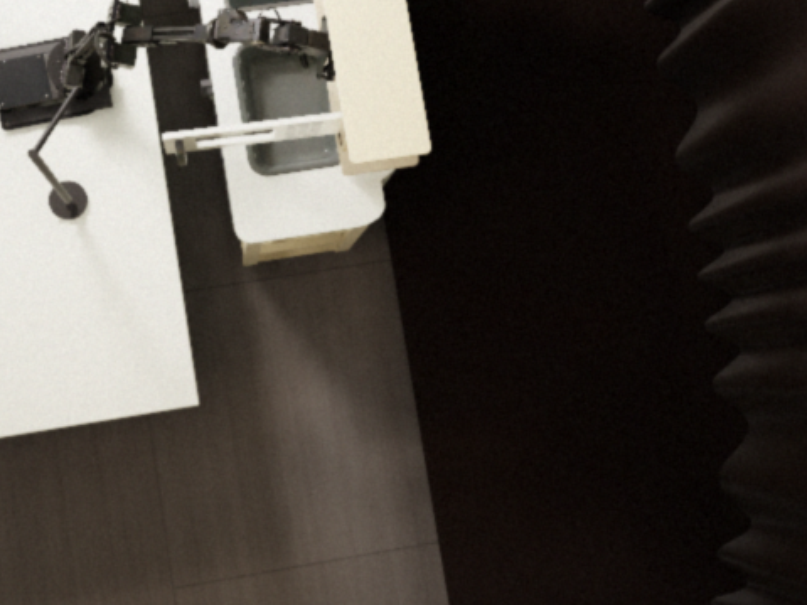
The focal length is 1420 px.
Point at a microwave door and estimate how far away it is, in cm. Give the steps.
Location: (334, 120)
Opposite edges: (165, 149), (338, 128)
Apparent span = √((338 − 165)² + (149 − 128)²) = 174 px
Physical span ≈ 26.7 cm
Depth = focal length × physical span ÷ apparent span = 1420 × 26.7 ÷ 174 = 217.9 cm
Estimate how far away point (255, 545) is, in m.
2.940
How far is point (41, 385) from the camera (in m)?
2.519
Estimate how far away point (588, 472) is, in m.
3.009
